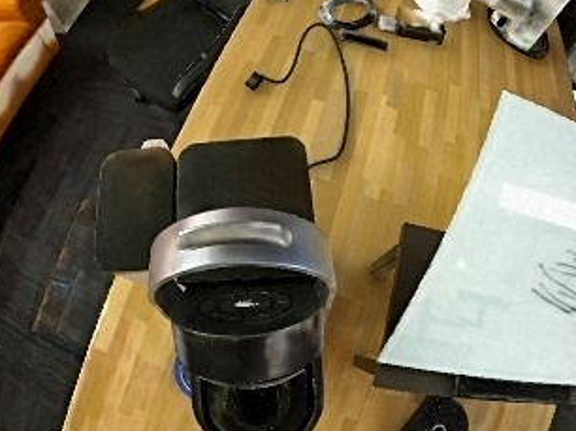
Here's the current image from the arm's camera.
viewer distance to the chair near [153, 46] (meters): 1.089
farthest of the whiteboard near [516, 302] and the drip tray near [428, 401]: drip tray
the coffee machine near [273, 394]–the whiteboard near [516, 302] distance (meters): 0.258
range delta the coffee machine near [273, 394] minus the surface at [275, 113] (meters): -0.368
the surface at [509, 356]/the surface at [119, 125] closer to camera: surface at [509, 356]
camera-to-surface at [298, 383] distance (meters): 0.302
